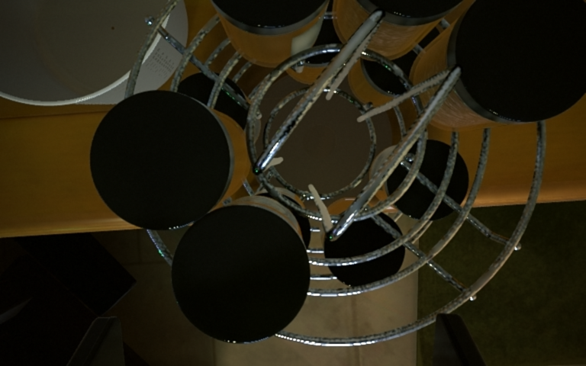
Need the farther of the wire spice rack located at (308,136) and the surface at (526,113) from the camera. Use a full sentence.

Between the wire spice rack located at (308,136) and the surface at (526,113), the more distant from the lens is the wire spice rack located at (308,136).

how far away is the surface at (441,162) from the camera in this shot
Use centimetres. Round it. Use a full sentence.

The range from the camera to the surface at (441,162) is 31 centimetres.

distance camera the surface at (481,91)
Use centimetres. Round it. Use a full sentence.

By my estimate, the surface at (481,91) is 17 centimetres from the camera.

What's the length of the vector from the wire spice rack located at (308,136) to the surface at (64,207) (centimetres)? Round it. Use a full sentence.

The distance of the wire spice rack located at (308,136) from the surface at (64,207) is about 18 centimetres.

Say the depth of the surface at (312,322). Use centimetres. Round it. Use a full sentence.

Seen from the camera, the surface at (312,322) lies at a depth of 130 centimetres.

